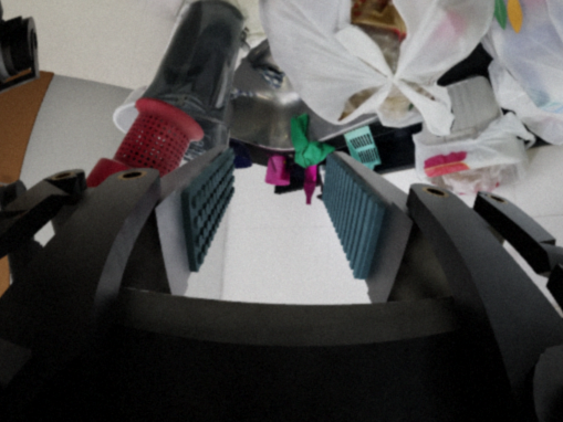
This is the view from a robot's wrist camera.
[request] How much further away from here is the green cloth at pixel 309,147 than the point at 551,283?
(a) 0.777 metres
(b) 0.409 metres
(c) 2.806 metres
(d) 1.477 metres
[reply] a
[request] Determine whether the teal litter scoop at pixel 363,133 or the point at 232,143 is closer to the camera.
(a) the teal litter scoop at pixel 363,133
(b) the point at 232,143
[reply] a
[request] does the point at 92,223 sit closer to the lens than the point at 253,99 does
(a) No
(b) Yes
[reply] b
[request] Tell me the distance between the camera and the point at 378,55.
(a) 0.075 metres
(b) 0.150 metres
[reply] b
